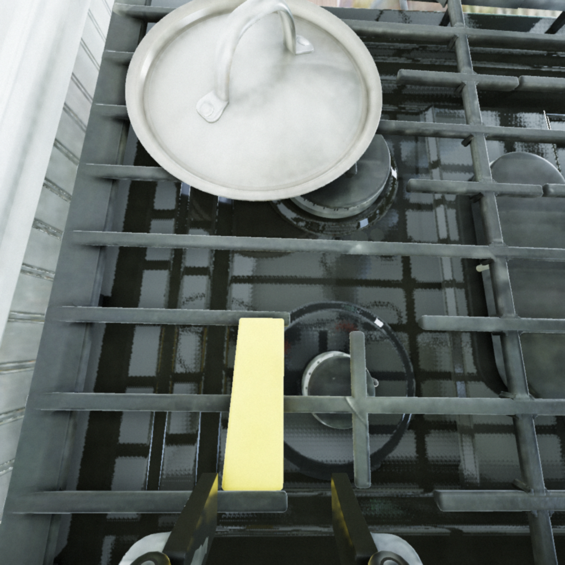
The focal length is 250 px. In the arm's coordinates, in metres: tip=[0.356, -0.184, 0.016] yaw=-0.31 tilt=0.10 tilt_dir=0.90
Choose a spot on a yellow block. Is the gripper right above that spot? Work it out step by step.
Yellow block: at (265, 446)
Spot straight below the gripper: (274, 489)
Offset right in the picture ≈ -0.004 m
Offset up in the picture ≈ 0.018 m
Picture right, in the arm's axes = (cos(yaw), sin(yaw)) = (cos(-0.31), sin(-0.31)) = (0.952, -0.305)
Picture up, in the arm's axes = (-sin(yaw), cos(yaw)) = (0.305, 0.952)
Move = offset right × picture right + offset up × picture up = -0.004 × (0.952, -0.305) + 0.018 × (0.305, 0.952) = (0.002, 0.018) m
Goal = tip + move = (0.356, -0.184) + (0.002, 0.018) = (0.358, -0.166) m
Distance to move = √(0.002² + 0.018²) = 0.018 m
Lined up (within 0.02 m)? 0.018 < 0.02, so yes
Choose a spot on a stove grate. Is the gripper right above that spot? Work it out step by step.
Stove grate: at (86, 252)
Spot straight below the gripper: (274, 489)
Offset right in the picture ≈ -0.126 m
Offset up in the picture ≈ 0.122 m
Picture right, in the arm's axes = (cos(yaw), sin(yaw)) = (cos(-0.31), sin(-0.31)) = (0.952, -0.305)
Picture up, in the arm's axes = (-sin(yaw), cos(yaw)) = (0.305, 0.952)
Move = offset right × picture right + offset up × picture up = -0.126 × (0.952, -0.305) + 0.122 × (0.305, 0.952) = (-0.083, 0.155) m
Goal = tip + move = (0.356, -0.184) + (-0.083, 0.155) = (0.273, -0.029) m
Distance to move = √((-0.083)² + 0.155²) = 0.176 m
Lined up (within 0.02 m)? 0.176 ≥ 0.02, so no
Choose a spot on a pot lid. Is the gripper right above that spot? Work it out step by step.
Pot lid: at (267, 78)
Spot straight below the gripper: (274, 489)
Offset right in the picture ≈ -0.006 m
Offset up in the picture ≈ 0.247 m
Picture right, in the arm's axes = (cos(yaw), sin(yaw)) = (cos(-0.31), sin(-0.31)) = (0.952, -0.305)
Picture up, in the arm's axes = (-sin(yaw), cos(yaw)) = (0.305, 0.952)
Move = offset right × picture right + offset up × picture up = -0.006 × (0.952, -0.305) + 0.247 × (0.305, 0.952) = (0.070, 0.237) m
Goal = tip + move = (0.356, -0.184) + (0.070, 0.237) = (0.426, 0.053) m
Distance to move = √(0.070² + 0.237²) = 0.247 m
Lined up (within 0.02 m)? 0.247 ≥ 0.02, so no
